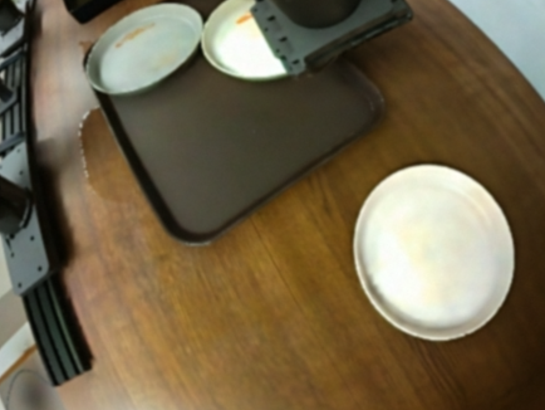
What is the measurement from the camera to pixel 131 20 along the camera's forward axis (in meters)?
0.45

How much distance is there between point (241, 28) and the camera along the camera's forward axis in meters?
0.43

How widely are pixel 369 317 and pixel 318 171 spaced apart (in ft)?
0.54

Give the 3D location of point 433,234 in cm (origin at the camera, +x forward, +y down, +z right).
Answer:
(31.9, 3.1, 17.2)

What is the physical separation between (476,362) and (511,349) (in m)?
0.05

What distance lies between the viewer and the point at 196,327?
0.31 meters

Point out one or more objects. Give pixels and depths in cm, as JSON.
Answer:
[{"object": "white plate", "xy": [425, 244], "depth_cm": 31.6}]

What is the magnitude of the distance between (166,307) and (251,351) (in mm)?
100

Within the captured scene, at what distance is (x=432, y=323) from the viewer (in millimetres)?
289

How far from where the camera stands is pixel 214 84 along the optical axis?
0.40m

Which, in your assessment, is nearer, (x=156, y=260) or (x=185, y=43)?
(x=156, y=260)

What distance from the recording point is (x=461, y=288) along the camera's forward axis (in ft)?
0.98

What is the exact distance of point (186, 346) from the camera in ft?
1.00

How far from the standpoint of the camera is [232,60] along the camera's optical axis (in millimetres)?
411

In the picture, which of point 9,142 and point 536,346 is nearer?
point 536,346

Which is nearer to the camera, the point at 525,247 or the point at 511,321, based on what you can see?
the point at 511,321

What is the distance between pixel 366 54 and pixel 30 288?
1.704 feet

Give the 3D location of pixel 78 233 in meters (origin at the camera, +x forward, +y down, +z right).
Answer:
(0.354, 0.031, -0.240)
